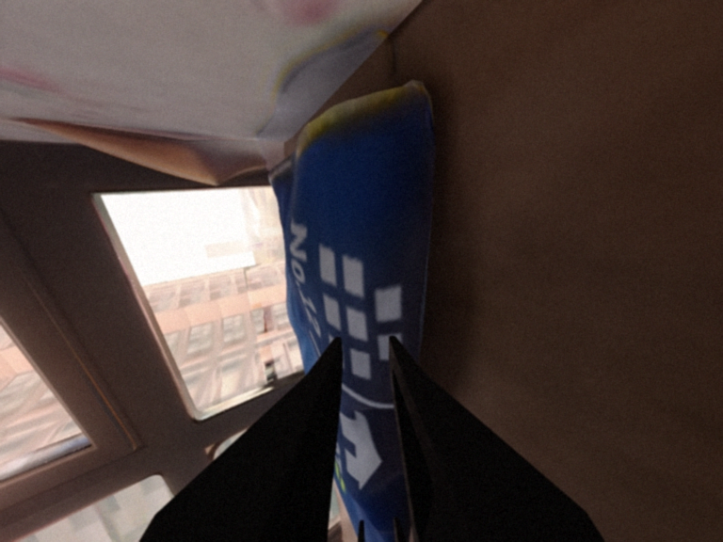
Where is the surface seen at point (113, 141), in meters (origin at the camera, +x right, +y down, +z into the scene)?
(-0.245, -0.128, 0.211)

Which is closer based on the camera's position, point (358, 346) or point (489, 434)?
point (489, 434)

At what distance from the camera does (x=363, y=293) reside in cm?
10.7

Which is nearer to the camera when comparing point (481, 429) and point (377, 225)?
point (481, 429)

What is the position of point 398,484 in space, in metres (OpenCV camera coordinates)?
(0.034, 0.192, 0.192)

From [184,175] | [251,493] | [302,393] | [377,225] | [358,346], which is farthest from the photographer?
[184,175]

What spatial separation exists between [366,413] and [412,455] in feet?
0.289

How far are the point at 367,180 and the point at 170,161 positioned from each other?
0.905 ft

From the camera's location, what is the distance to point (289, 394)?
6.1 cm

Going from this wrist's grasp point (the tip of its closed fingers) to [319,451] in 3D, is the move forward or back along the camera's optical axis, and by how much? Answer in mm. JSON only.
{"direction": "back", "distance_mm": 29}

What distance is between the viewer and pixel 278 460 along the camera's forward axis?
0.137 ft

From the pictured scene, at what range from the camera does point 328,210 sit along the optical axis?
11.9 centimetres

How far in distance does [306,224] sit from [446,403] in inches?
4.56

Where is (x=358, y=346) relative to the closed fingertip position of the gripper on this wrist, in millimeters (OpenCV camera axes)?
(-4, 6, 16)

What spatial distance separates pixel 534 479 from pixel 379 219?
0.293ft

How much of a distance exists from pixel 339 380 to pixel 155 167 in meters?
0.314

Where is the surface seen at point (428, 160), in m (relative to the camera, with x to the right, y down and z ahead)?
(0.030, -0.049, 0.094)

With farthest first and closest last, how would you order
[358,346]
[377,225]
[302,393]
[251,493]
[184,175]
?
1. [184,175]
2. [358,346]
3. [377,225]
4. [302,393]
5. [251,493]

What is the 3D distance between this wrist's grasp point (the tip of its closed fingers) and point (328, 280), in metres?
0.042

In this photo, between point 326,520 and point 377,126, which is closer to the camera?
point 326,520

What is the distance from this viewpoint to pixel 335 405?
0.087 m

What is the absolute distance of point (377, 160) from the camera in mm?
102

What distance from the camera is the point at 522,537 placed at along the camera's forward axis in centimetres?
3.0

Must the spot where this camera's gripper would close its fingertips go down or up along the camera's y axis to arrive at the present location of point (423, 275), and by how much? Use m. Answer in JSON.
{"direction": "up", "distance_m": 0.036}

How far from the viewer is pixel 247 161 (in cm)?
30.7

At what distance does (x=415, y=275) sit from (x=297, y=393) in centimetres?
6.7

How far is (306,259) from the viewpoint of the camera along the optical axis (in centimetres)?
13.4
